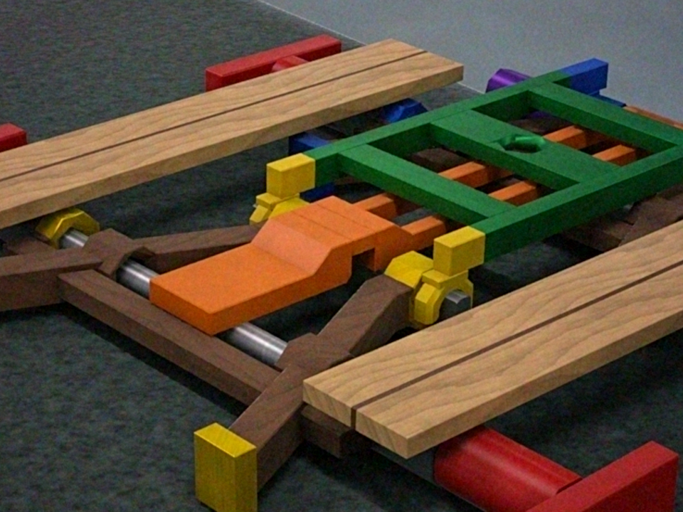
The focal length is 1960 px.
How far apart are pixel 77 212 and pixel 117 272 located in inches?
0.94

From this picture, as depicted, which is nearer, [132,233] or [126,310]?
[126,310]

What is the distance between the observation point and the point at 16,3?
697 millimetres

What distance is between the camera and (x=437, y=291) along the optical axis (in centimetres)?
46.2

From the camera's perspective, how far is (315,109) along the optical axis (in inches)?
21.39

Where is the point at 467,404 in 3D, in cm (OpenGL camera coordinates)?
(2.6, -3.0, -39.6)

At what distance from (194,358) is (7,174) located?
0.09 m

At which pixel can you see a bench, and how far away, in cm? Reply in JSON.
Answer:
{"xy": [493, 368], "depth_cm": 41.0}

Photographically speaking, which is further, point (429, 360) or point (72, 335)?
point (72, 335)

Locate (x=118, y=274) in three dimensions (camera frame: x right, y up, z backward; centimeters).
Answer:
(-5.4, -0.4, -47.9)

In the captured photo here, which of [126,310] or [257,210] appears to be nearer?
[126,310]

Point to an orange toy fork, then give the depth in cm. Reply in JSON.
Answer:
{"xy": [308, 265], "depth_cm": 46.5}

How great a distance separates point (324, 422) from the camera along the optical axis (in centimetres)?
41.3

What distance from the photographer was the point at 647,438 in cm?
43.1

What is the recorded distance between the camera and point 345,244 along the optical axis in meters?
0.47

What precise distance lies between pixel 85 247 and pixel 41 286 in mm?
16

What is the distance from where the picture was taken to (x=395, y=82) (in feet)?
1.85

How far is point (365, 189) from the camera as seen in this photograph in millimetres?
553

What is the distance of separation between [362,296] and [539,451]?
6.2cm
